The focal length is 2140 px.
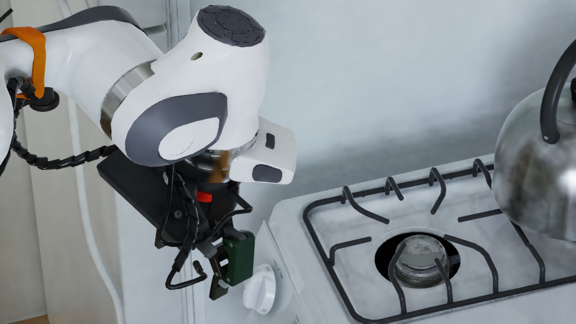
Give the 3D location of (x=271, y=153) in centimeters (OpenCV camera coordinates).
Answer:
(-1.6, -0.8, 216.1)

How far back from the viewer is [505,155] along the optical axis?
8.247 ft

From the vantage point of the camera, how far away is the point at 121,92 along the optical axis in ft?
6.692

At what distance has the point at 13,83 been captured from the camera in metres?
1.993

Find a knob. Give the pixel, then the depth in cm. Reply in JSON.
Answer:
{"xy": [263, 280], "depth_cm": 256.4}

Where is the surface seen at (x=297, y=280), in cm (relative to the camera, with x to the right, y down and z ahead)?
(1.1, 14.1, 253.1)

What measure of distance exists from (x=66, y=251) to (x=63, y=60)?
1.222 metres

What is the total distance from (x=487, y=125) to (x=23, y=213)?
1130 mm

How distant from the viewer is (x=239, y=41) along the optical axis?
205.2cm

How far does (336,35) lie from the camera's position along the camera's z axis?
2.608 meters

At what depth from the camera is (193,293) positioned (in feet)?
9.239

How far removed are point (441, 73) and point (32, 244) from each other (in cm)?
120.8

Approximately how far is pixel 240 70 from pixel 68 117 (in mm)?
548

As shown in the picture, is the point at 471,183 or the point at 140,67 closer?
the point at 140,67

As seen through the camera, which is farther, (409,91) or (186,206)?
(409,91)

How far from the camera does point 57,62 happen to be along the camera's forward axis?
2070 mm

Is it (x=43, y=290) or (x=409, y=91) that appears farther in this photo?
(x=43, y=290)

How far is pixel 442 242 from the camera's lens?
2.676 m

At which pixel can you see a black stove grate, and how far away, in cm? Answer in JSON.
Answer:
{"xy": [507, 293], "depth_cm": 247.9}
